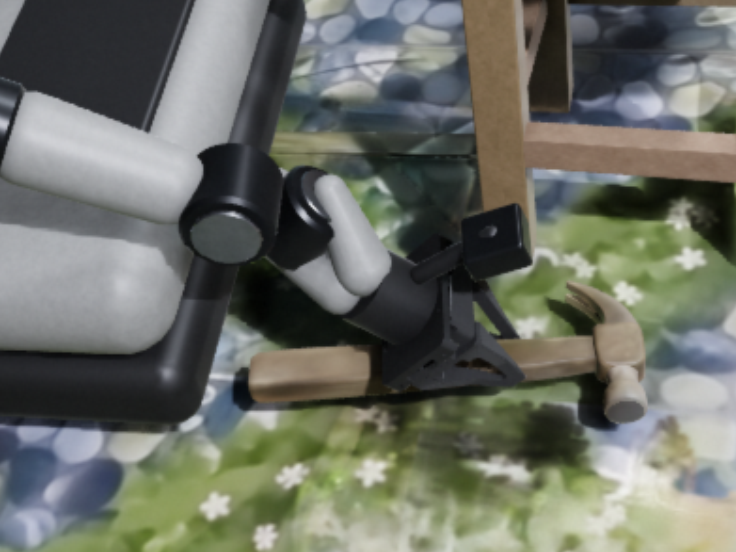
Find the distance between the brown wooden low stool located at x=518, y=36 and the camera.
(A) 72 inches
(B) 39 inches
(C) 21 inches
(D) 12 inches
B
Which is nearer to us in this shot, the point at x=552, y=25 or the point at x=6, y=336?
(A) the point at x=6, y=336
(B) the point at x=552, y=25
A
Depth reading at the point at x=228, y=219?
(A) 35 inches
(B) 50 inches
A
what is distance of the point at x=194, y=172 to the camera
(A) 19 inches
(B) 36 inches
B
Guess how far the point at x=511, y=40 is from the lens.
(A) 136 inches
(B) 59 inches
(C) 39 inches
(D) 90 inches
C
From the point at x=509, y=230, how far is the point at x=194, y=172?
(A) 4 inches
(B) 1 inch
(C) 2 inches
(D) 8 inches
D
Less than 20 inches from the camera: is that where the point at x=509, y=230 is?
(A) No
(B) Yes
A
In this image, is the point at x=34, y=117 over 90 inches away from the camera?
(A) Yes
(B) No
B
